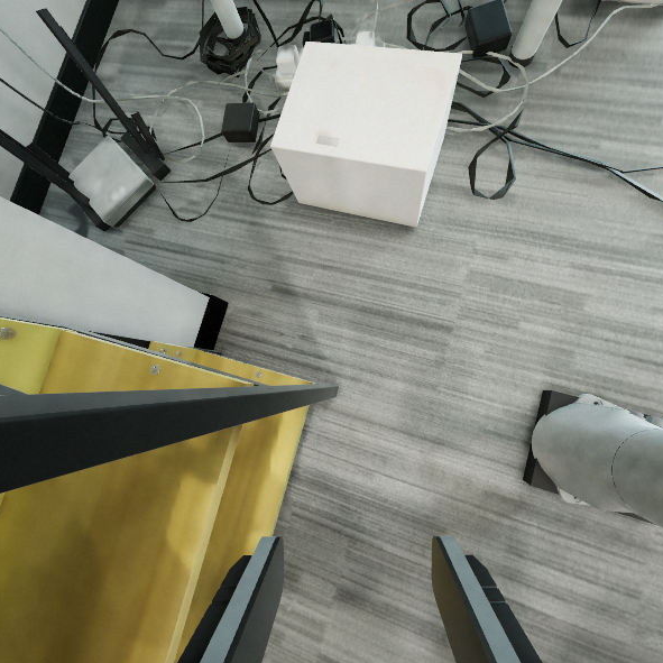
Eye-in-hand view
displacement to point (43, 589), fingertip origin, gripper axes
[1] 30.8 cm to the left, 16.6 cm up, 14.5 cm forward [2] 30.8 cm to the left, 16.6 cm down, 14.5 cm forward [3] 30.8 cm to the right, 16.6 cm up, 14.5 cm forward [4] 30.8 cm to the right, 16.6 cm down, 14.5 cm forward
Answer: 2
Quick one: is point (235, 489) leftward of the tool tip?
[1] Yes [2] No
Answer: 1
